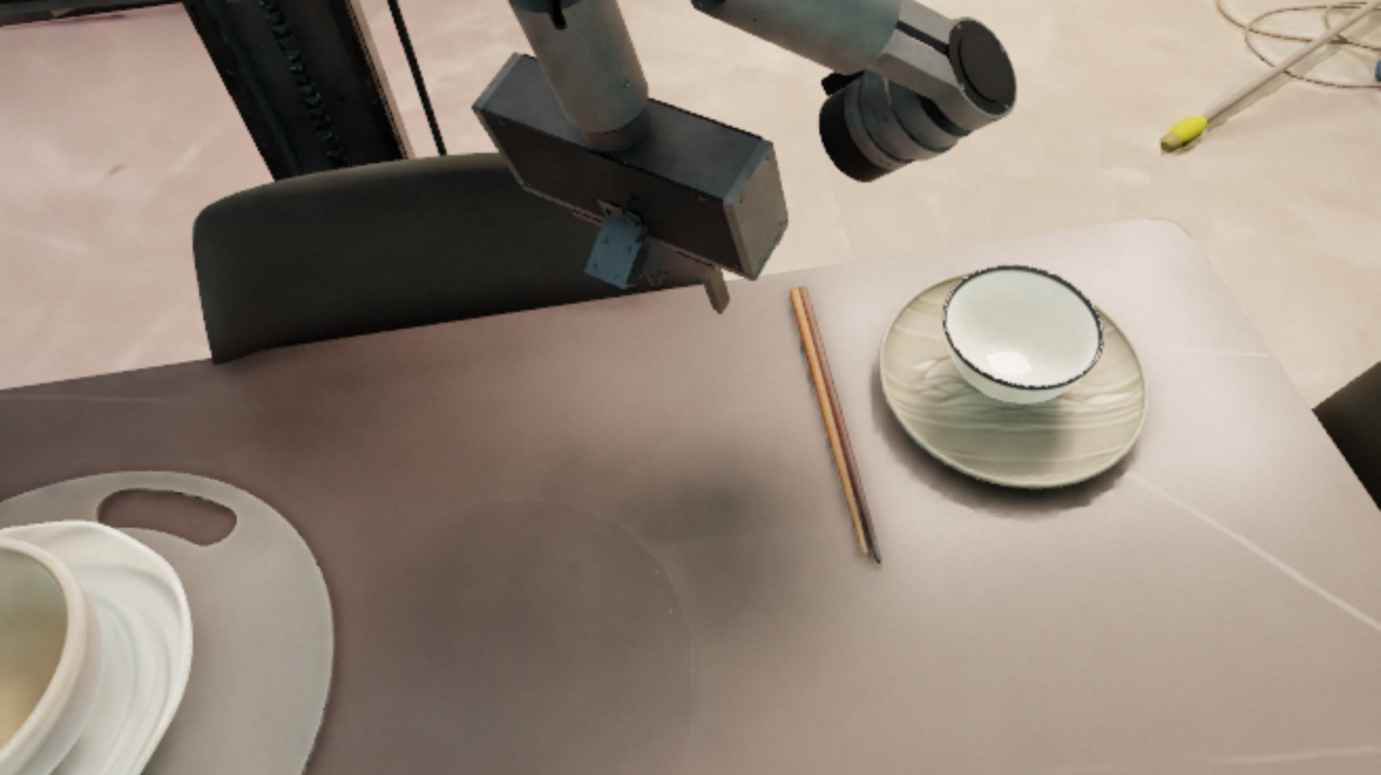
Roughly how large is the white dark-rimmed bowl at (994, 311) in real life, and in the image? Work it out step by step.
True size ≈ 11.3 cm
Edge pixels: (945, 334), (1104, 334)
Size in the image = 1104 − 945 = 159 px
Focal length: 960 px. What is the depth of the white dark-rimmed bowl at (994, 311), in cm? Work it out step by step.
Depth = focal length × true size ÷ size in the image = 960 × 11.3 ÷ 159 = 68.2 cm
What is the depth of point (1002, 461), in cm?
68.3
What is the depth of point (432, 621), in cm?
60.7
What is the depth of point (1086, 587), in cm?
63.2
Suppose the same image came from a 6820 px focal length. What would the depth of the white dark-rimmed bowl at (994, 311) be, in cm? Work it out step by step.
Depth = focal length × true size ÷ size in the image = 6820 × 11.3 ÷ 159 = 484.7 cm
